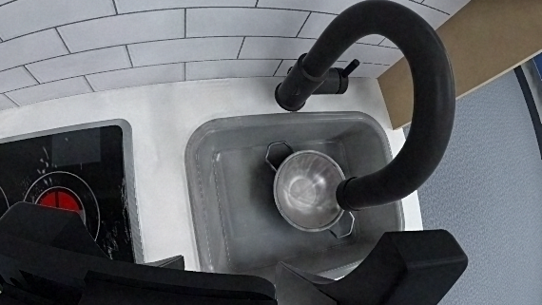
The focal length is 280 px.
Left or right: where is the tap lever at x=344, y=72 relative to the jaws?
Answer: Right
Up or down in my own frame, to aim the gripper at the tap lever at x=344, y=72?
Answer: Up
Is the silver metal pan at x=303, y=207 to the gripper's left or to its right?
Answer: Right
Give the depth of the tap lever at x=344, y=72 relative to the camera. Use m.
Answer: Around 0.250 meters
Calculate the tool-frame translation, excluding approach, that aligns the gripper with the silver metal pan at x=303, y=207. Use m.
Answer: Right by 0.082 meters, then down by 0.086 meters
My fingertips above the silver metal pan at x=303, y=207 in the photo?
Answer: No
